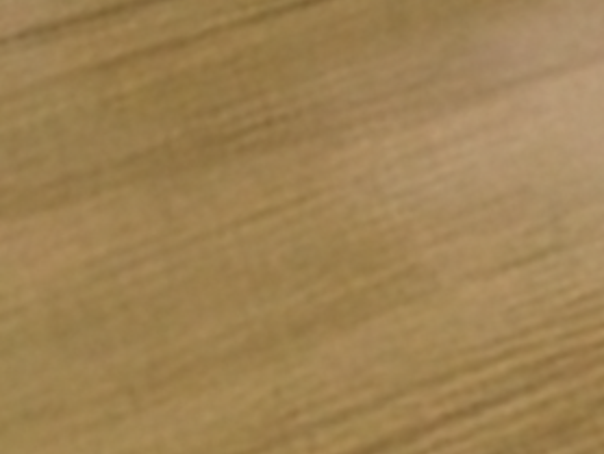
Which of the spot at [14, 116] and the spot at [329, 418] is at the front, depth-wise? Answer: spot at [329, 418]
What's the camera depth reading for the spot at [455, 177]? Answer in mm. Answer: 247
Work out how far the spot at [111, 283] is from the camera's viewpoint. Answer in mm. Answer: 218
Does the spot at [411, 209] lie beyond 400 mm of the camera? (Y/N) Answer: N
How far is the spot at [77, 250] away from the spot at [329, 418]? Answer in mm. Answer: 73
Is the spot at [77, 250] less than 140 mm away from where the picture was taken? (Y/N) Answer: N
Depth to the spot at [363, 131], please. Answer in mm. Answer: 254
